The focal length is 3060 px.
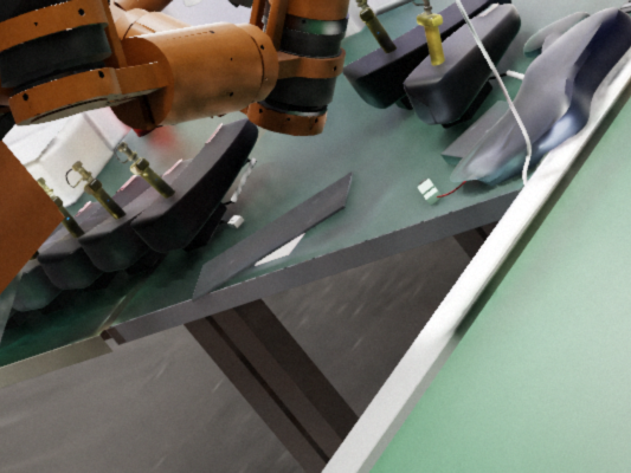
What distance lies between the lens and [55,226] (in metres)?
2.865

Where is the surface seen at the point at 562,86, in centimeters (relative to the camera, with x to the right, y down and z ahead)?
(23.0, -13.9, 284.5)

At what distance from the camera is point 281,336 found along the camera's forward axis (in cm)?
340.7

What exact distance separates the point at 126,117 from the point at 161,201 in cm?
63.2

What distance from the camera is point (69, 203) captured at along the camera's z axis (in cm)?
379.1

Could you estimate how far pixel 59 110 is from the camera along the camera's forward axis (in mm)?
2548

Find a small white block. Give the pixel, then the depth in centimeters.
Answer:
(430, 188), 296.1 centimeters

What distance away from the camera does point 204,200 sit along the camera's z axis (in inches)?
129.48

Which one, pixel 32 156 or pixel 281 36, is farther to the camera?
pixel 32 156

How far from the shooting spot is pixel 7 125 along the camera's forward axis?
104.27 inches

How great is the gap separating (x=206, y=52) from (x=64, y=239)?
787 millimetres

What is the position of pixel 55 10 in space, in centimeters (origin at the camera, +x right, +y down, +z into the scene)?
(-21.6, -18.8, 253.3)

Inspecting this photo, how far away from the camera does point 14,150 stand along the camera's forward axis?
394.4 cm

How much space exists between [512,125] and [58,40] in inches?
21.46

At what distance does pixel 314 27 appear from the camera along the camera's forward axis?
2.788 meters

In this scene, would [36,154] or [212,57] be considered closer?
[212,57]

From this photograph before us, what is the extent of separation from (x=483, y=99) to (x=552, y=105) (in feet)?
0.852

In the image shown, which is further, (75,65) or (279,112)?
(279,112)
